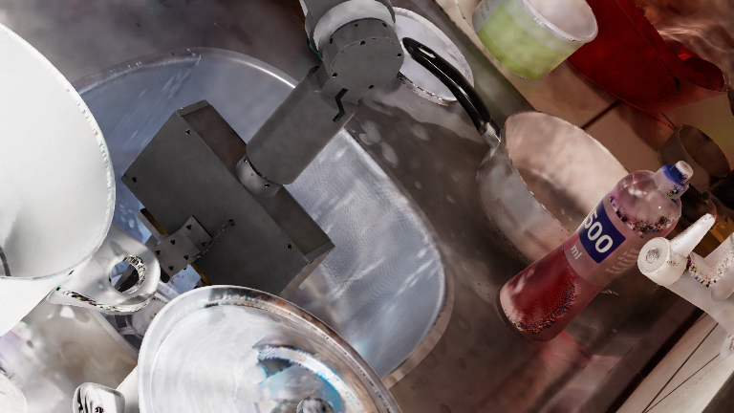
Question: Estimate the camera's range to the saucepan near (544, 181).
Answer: 1.81 m

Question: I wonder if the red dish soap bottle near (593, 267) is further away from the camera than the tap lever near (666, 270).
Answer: yes

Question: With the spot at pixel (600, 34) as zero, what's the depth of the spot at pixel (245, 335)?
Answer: -0.86 m

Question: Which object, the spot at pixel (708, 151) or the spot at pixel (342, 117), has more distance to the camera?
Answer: the spot at pixel (708, 151)

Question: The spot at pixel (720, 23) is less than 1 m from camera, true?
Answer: no

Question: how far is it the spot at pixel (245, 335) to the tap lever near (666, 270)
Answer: 0.31 m

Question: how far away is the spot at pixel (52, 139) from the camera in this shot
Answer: 1.25 m

